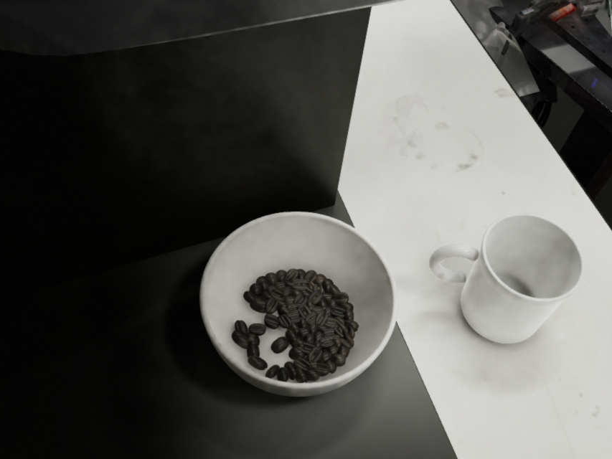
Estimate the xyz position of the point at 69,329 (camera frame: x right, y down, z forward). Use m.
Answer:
(-0.148, 0.063, 0.454)

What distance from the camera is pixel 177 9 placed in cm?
4.0

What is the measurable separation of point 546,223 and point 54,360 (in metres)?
0.35

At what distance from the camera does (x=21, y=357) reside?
1.448 ft

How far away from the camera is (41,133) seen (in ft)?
1.17

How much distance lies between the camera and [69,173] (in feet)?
1.27

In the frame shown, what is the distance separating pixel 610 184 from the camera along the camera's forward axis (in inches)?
70.25

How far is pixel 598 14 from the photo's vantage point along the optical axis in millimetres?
926

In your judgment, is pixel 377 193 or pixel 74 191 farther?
pixel 377 193

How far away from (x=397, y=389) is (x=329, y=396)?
0.139 ft

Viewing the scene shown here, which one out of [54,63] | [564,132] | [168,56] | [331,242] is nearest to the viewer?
[54,63]

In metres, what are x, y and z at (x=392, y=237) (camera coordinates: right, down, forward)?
(0.072, 0.007, 0.603)

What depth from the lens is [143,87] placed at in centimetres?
35.6

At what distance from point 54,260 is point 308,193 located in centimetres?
17.0

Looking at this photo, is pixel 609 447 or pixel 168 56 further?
pixel 609 447

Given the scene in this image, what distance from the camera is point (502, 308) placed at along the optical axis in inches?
20.12

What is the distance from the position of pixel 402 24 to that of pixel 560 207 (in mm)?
256
